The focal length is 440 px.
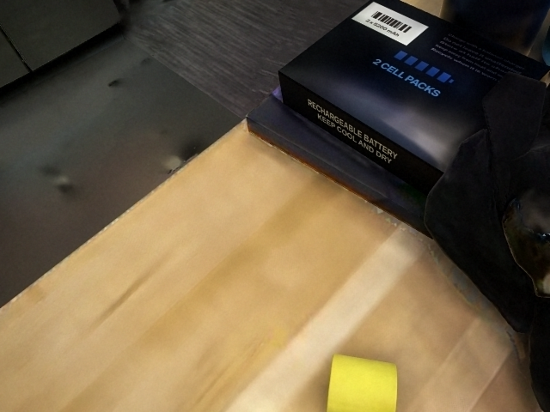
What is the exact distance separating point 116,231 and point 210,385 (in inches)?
5.78

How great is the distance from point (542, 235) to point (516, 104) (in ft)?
0.325

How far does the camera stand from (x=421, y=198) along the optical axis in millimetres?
323

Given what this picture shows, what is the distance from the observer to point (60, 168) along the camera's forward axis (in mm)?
1751

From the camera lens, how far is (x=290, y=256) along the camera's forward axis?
0.328 metres

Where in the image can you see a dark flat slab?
[353,167]

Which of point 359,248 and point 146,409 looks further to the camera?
point 359,248

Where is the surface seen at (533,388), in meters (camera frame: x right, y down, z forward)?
(0.137, 0.097, 0.236)

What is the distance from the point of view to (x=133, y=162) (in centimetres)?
173.6

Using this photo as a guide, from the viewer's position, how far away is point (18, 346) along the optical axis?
0.309m

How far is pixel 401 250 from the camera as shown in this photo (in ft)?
1.056

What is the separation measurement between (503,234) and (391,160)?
3.82 inches

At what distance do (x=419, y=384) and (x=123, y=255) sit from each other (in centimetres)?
22.9

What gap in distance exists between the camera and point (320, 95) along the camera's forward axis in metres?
0.338

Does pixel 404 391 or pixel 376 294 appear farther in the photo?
pixel 376 294

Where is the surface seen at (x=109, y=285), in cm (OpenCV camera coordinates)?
(-12.3, 5.9, 32.9)

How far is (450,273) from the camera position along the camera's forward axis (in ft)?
1.012

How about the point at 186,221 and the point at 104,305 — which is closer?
the point at 104,305
